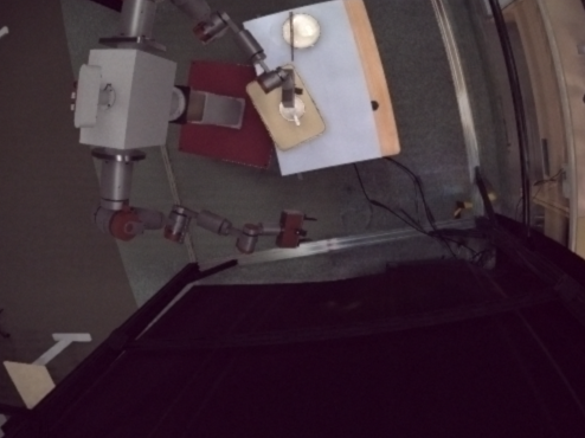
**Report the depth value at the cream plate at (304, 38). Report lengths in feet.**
I'd estimate 5.2 ft.

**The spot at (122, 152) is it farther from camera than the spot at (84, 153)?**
nope

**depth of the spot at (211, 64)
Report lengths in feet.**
It's roughly 6.4 ft from the lens.

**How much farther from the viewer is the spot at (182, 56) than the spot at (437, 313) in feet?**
Around 3.2 ft, I think.

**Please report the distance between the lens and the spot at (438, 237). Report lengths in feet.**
It's 7.6 ft away.

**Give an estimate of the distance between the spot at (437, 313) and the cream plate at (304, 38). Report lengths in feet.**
They're about 4.4 ft apart.

